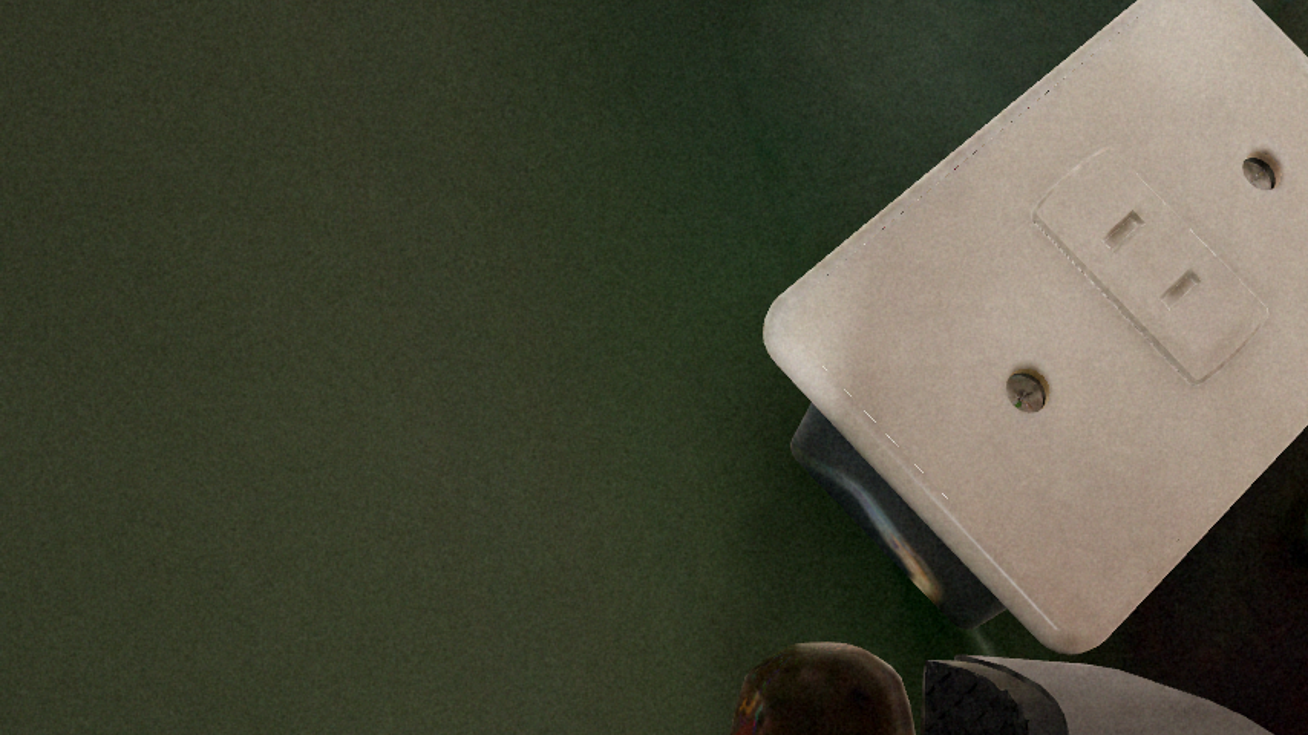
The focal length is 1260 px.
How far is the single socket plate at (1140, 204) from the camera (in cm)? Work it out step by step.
Physical span ≈ 7.3 cm
Opposite edges: (949, 156), (1261, 474)
Span in the image = √((1261 − 949)² + (474 − 156)²) = 445 px
Distance = focal length × physical span / span in the image = 1260 × 7.3 / 445 = 20.7 cm
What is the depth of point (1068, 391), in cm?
20.0
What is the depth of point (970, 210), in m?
0.20
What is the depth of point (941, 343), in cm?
19.8
